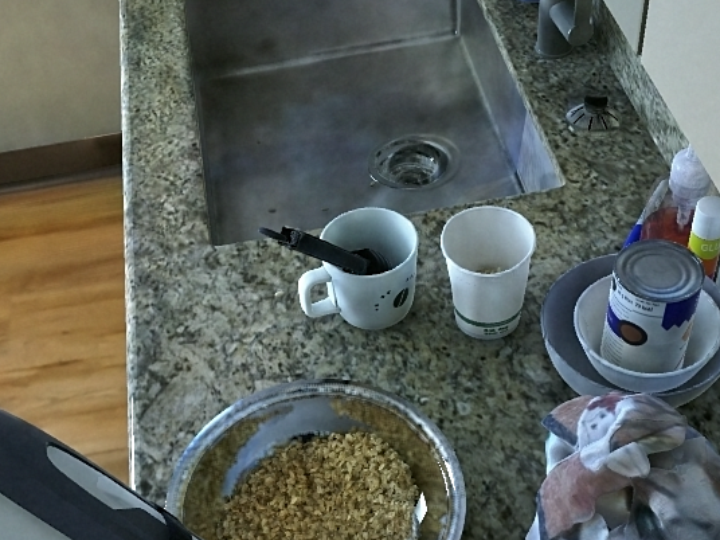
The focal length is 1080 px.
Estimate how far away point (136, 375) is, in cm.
106.5
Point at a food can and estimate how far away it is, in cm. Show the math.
Position in the image: (633, 324)
Edge pixels: (608, 299), (695, 313)
Apparent span = sqrt((695 - 608)^2 + (313 - 299)^2) = 88 px
Actual span: about 7.2 cm
Depth = focal length * actual span / apparent span = 1080 * 7.2 / 88 = 88.4 cm
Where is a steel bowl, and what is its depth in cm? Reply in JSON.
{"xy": [211, 485], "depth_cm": 92.2}
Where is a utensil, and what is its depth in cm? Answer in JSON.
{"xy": [290, 237], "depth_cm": 90.6}
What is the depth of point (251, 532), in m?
0.91
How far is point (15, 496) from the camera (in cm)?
38.8
